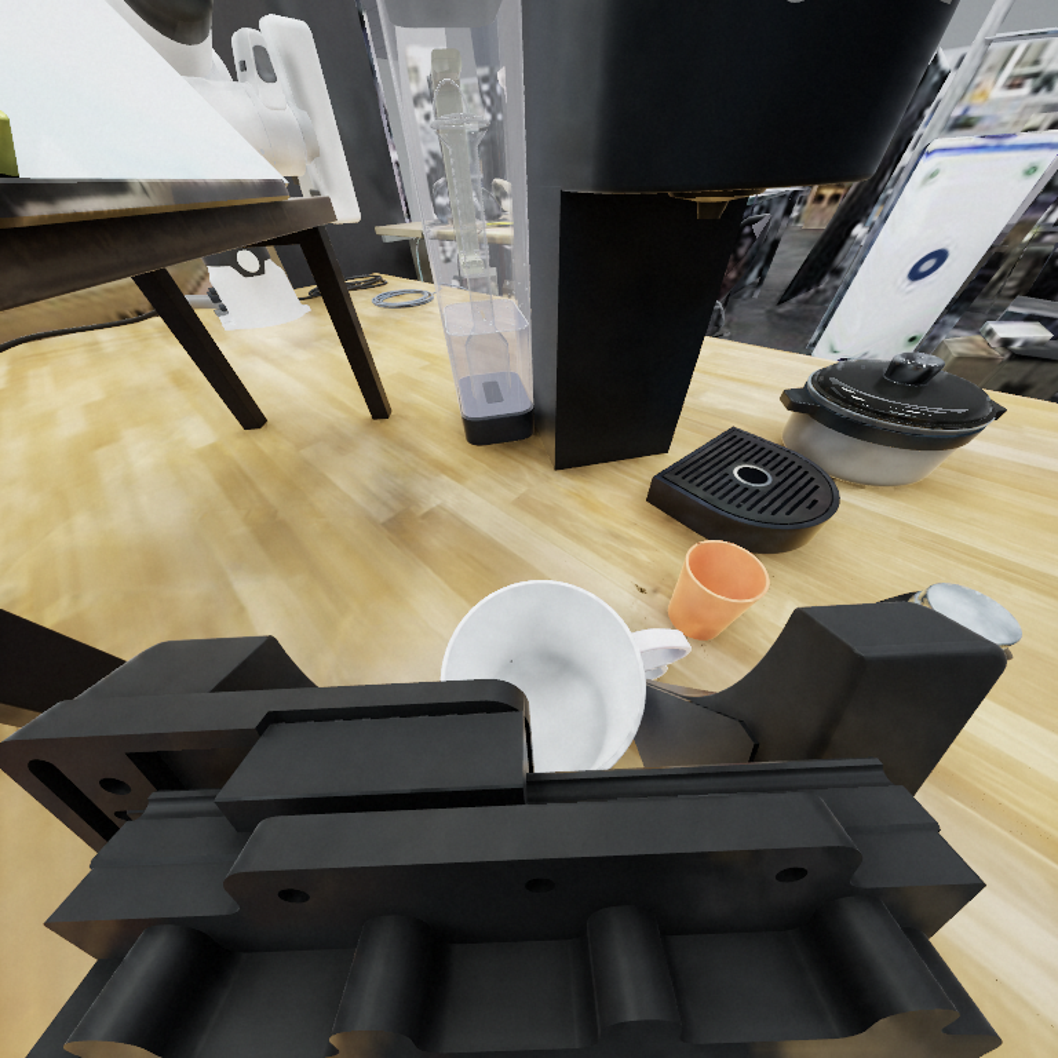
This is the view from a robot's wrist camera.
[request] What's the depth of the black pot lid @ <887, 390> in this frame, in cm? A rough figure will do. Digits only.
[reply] 26
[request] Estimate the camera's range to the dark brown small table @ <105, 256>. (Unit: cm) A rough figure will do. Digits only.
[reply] 12
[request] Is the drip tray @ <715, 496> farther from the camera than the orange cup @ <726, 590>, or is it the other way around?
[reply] drip tray
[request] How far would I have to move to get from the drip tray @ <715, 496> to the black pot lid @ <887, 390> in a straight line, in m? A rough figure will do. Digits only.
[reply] 0.17
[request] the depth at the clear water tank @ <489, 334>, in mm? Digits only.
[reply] 284
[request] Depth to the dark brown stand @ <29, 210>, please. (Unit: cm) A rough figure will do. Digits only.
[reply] 9
